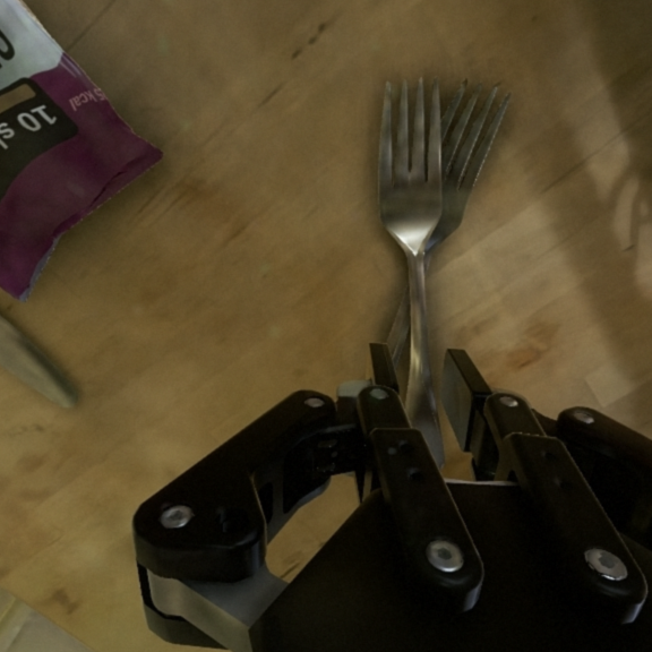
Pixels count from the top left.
Query: Find the distance between the fork at pixel (x=397, y=212) and the camera. Use a full sentence.
Result: From the look of it, the fork at pixel (x=397, y=212) is 19 cm from the camera.
Query: Between the point at (x=478, y=387) and the point at (x=177, y=594), which is further from where the shot was taken? Use a full sentence.
Result: Between the point at (x=177, y=594) and the point at (x=478, y=387), the one lying at greater depth is the point at (x=478, y=387).
Query: Is the point at (x=0, y=221) further away from the camera than the point at (x=300, y=401)?
Result: Yes.
Query: Between the point at (x=415, y=490) and the point at (x=109, y=178), which is at greater depth? Use a full sentence.
Result: Between the point at (x=415, y=490) and the point at (x=109, y=178), the one lying at greater depth is the point at (x=109, y=178).
Query: Could you work out the distance between the point at (x=300, y=401) and the fork at pixel (x=397, y=212)? Use a full sentence.
Result: The straight-line distance between the point at (x=300, y=401) and the fork at pixel (x=397, y=212) is 11 cm.
